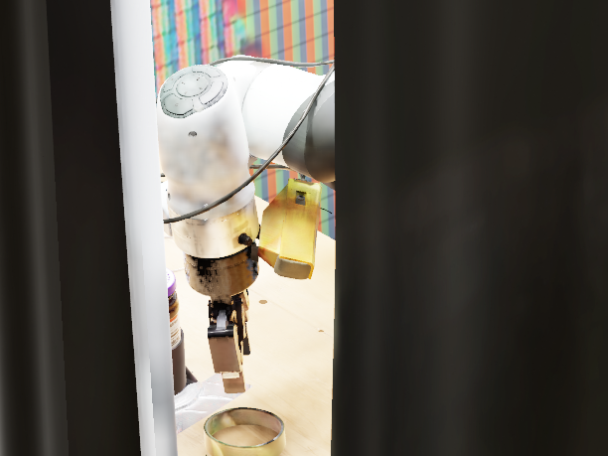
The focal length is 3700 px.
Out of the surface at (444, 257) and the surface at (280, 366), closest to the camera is the surface at (444, 257).
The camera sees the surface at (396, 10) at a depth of 9.6 feet.
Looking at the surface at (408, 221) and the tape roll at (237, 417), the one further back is the tape roll at (237, 417).
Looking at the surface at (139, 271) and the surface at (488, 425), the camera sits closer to the surface at (139, 271).
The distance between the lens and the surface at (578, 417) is 10.9 feet.
